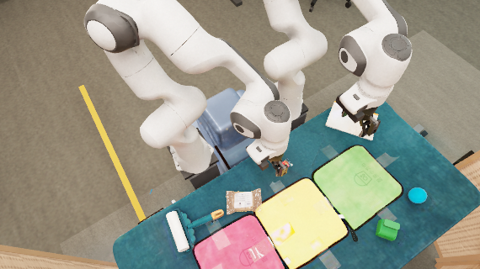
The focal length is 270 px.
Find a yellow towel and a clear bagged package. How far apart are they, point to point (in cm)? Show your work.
Yellow towel: at (302, 228), depth ≈ 107.6 cm
Clear bagged package: at (236, 205), depth ≈ 108.3 cm
Gap across the image ≈ 28.2 cm
Depth gap = 108.3 − 107.6 = 0.7 cm
Distance = √(gap across the image² + depth gap²) = √(28.2² + 0.7²) = 28.2 cm
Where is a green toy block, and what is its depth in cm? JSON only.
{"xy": [387, 230], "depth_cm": 102.5}
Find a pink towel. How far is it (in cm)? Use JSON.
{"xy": [250, 259], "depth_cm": 103.6}
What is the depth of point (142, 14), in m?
0.592
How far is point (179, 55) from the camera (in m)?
0.629
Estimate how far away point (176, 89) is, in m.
0.829
